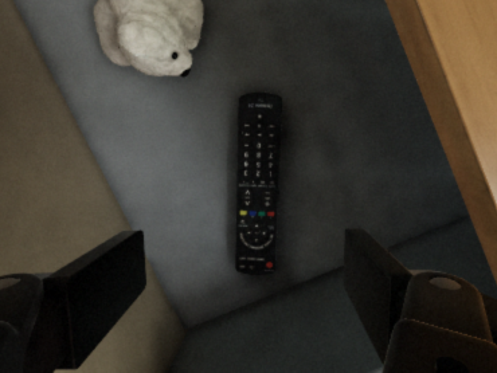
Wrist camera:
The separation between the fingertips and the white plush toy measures 26.7 centimetres.
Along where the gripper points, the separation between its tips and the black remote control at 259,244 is 22.6 centimetres.
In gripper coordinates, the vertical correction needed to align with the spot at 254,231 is 6.5 centimetres down.
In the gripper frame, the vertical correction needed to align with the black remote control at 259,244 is 8.2 centimetres down.
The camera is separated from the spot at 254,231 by 33.9 centimetres.
